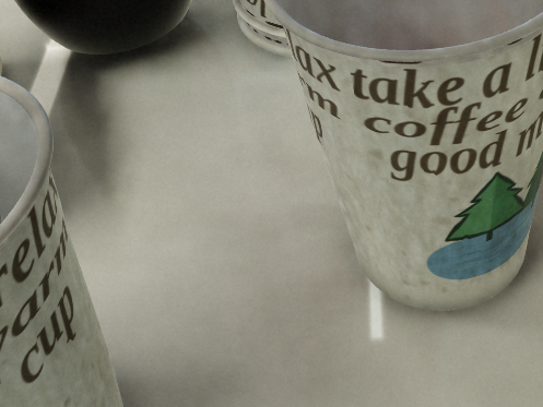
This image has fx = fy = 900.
camera range to pixel column 452, row 118: 8.8 in
pixel column 524, row 111–pixel column 452, row 118 distance: 0.9 in
camera distance pixel column 361, row 255 minus pixel column 524, row 111: 2.7 in
sensor-to-pixel column 422, row 59 distance: 8.1 in
distance between pixel column 361, row 255 and pixel column 500, row 223: 2.1 in
how much farther pixel column 264, row 182 is than pixel column 500, row 223: 3.4 in
